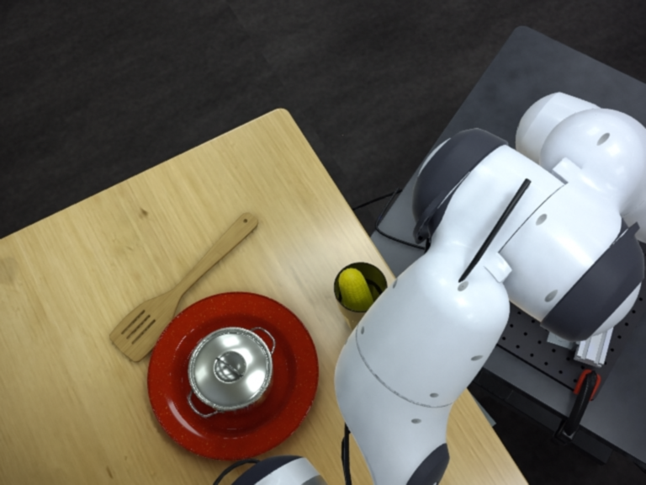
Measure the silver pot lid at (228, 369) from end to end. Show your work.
Physical span ≈ 12.2 cm
Edges: (188, 369), (272, 369)
Span in pixels = 272 - 188 = 84 px
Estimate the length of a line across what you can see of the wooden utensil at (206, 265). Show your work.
Physical span ≈ 30.0 cm
Edges: (120, 351), (255, 217)
Span in pixels = √((255 - 120)² + (351 - 217)²) = 190 px
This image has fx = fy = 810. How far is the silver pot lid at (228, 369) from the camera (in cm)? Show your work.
Distance = focal length × physical span / span in pixels = 810 × 12.2 / 84 = 117.6 cm
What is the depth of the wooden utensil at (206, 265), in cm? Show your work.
Distance = focal length × physical span / span in pixels = 810 × 30.0 / 190 = 127.9 cm
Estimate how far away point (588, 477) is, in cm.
193.1
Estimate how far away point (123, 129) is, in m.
2.409
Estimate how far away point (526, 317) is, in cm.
132.7
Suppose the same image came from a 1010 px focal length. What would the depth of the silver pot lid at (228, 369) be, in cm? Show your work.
Distance = focal length × physical span / span in pixels = 1010 × 12.2 / 84 = 146.7 cm
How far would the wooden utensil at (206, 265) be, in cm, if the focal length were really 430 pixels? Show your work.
Distance = focal length × physical span / span in pixels = 430 × 30.0 / 190 = 67.9 cm
